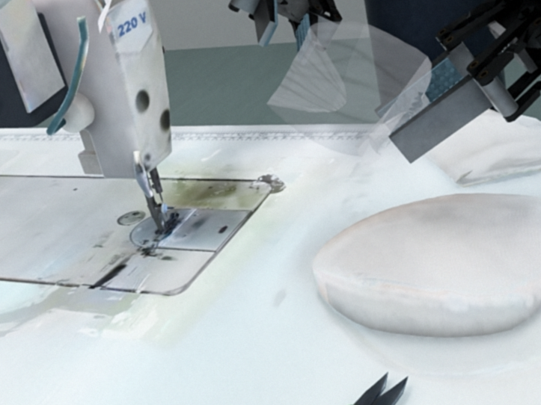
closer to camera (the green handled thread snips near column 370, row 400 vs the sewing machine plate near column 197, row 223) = the green handled thread snips
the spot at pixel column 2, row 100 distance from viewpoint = 0.631m
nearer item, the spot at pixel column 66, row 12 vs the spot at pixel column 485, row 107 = the spot at pixel column 485, row 107
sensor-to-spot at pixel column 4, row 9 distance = 0.601m
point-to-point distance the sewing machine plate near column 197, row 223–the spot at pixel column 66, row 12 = 0.208m
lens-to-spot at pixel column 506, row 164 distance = 0.702m
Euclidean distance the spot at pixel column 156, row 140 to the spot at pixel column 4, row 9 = 0.154m
